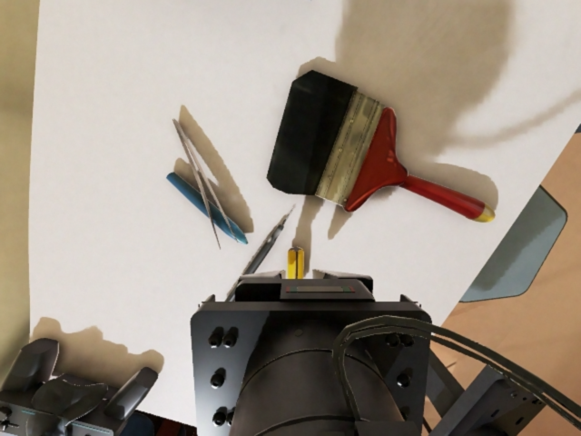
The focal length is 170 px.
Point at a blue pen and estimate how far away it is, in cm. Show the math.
Position in the image: (175, 179)
Opposite edges: (168, 173), (205, 207)
Span in pixels = √((205 - 168)² + (207 - 173)²) = 50 px
Real span ≈ 4.6 cm
Depth = focal length · real span / span in pixels = 170 · 4.6 / 50 = 15.6 cm
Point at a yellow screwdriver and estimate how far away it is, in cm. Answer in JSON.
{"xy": [293, 268], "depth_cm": 18.2}
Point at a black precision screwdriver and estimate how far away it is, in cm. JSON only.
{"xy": [265, 252], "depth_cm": 18.4}
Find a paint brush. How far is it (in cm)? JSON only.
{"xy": [328, 112], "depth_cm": 15.5}
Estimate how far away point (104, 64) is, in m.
0.154
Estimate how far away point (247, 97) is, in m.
0.161
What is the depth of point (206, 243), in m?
0.193
